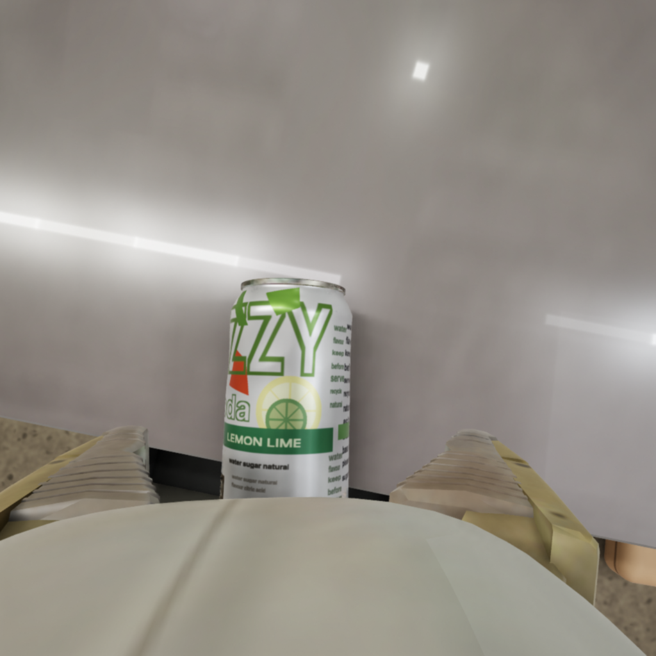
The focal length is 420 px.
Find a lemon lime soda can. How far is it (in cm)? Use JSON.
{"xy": [262, 424], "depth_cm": 18.4}
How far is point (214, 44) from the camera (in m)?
0.273
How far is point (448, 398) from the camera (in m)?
0.245
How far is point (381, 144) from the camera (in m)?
0.264
